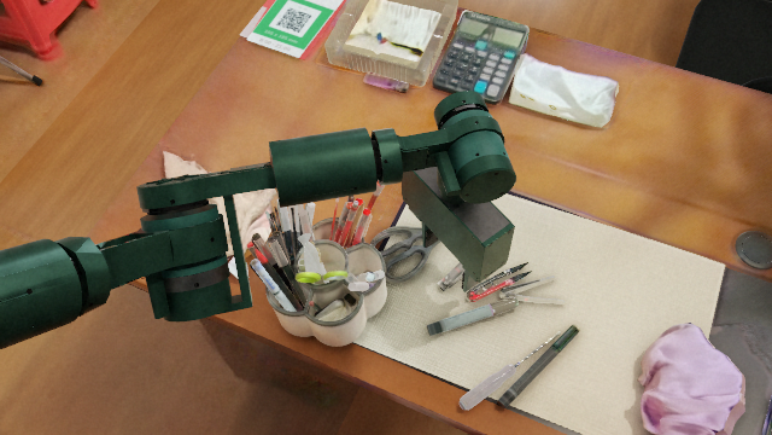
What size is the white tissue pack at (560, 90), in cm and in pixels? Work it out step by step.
Actual size ≈ 16.2 cm
Edge pixels: (515, 77), (613, 107)
Size in the image = √((613 - 515)² + (107 - 77)²) = 102 px
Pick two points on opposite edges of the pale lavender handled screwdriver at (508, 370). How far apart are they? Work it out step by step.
Actual size ≈ 16.7 cm
Edge pixels: (460, 407), (560, 332)
Size in the image = √((560 - 460)² + (407 - 332)²) = 125 px
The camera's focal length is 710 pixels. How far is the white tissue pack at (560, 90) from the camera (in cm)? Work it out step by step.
Distance = focal length · actual size / size in the image = 710 · 16.2 / 102 = 112.8 cm
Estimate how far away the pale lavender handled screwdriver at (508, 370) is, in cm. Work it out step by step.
Distance = focal length · actual size / size in the image = 710 · 16.7 / 125 = 94.9 cm
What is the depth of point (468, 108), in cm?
65.9
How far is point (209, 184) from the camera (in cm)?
60.9
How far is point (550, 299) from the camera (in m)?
0.958
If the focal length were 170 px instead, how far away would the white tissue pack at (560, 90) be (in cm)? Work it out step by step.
Distance = focal length · actual size / size in the image = 170 · 16.2 / 102 = 27.0 cm
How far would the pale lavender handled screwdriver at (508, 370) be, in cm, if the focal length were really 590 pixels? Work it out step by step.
Distance = focal length · actual size / size in the image = 590 · 16.7 / 125 = 78.8 cm
